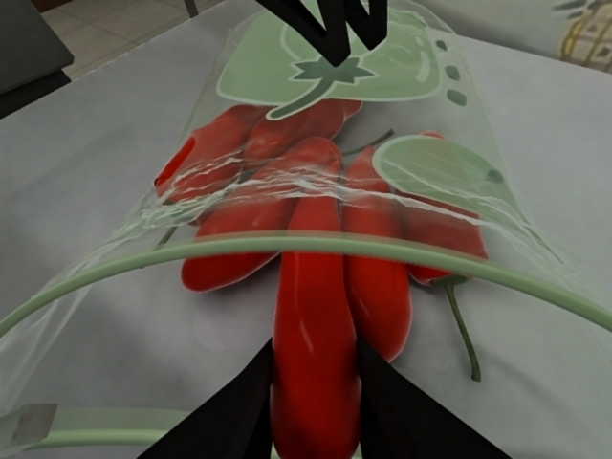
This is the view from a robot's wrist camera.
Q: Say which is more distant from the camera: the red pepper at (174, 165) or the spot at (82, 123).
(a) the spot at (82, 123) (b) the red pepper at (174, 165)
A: a
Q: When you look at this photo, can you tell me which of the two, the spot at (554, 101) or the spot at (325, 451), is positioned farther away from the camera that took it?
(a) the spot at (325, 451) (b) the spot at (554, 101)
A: b
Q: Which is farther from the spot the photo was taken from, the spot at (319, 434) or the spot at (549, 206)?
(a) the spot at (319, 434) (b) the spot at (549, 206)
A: b
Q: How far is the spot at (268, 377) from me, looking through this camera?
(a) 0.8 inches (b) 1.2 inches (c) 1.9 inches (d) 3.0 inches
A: d
